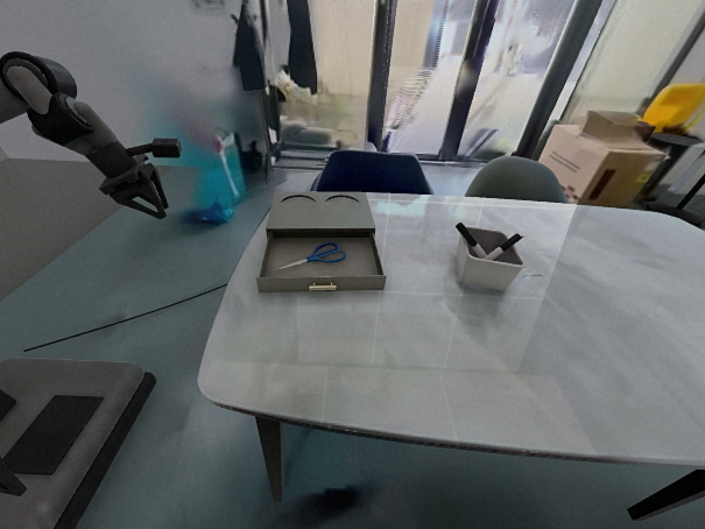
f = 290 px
What's the range from the camera to the scissors at (x=312, y=256)?
0.608 m

What's the range from the camera to the square pen cup at (x=476, y=275)?
0.559 m

What's the range from the camera to the case at (x=300, y=214)?
0.669 m

What's the range from the camera to the spot at pixel (x=22, y=513)?
0.664 m

What's the range from the camera to the spot at pixel (x=154, y=380)?
1.044 m

What's the range from the camera to the spot at pixel (x=104, y=187)?
0.468 m

Check whether the distance from the camera to the spot at pixel (x=228, y=379) is below 0.21 m.
No

